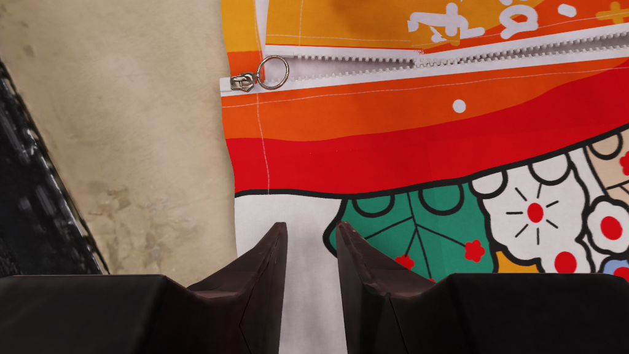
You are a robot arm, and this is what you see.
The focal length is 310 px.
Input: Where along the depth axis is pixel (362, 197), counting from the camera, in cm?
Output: approximately 17.3 cm
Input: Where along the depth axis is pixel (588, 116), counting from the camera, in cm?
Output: approximately 17.8 cm
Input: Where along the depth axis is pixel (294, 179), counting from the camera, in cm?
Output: approximately 17.5 cm
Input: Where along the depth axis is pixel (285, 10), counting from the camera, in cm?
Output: approximately 18.7 cm
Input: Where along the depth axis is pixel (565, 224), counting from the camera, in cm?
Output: approximately 17.1 cm
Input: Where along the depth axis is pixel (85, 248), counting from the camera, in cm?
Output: approximately 18.3 cm
